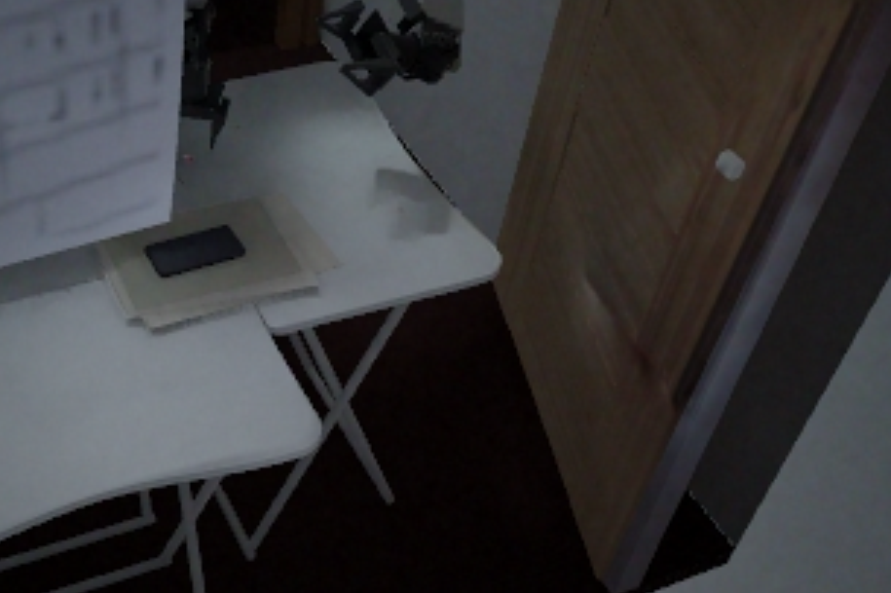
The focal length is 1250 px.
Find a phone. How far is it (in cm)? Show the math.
Position in the image: (191, 246)
Endpoints: (151, 263), (239, 239)
Size in the image = √((239 - 151)² + (263 - 239)²) = 91 px
Real size ≈ 13.6 cm
Depth = focal length · real size / size in the image = 1250 · 13.6 / 91 = 186.8 cm
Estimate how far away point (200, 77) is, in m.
1.86
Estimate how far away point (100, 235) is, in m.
1.19
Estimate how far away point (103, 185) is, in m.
1.14
